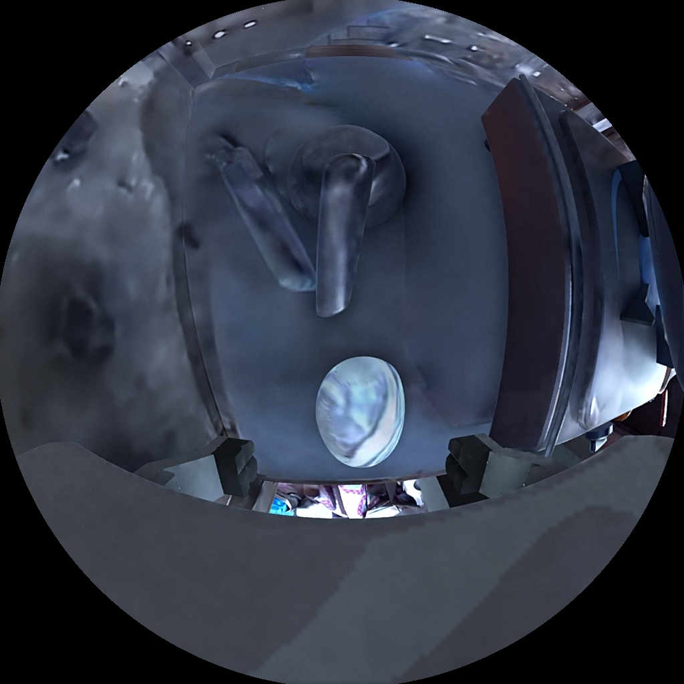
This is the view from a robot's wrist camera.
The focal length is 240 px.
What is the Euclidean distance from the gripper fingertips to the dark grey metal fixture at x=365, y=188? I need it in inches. 4.9 in
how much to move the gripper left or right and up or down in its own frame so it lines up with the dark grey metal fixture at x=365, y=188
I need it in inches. 0.3 in right and 4.8 in up
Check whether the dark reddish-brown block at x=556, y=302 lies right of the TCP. yes
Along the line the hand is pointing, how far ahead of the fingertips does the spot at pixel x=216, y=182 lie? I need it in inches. 4.3 in
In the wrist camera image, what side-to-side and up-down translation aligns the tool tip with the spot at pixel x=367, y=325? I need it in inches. 0.6 in right and 2.0 in up
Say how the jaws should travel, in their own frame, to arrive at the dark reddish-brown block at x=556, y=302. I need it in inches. 5.7 in right, 2.8 in up and 1.6 in forward
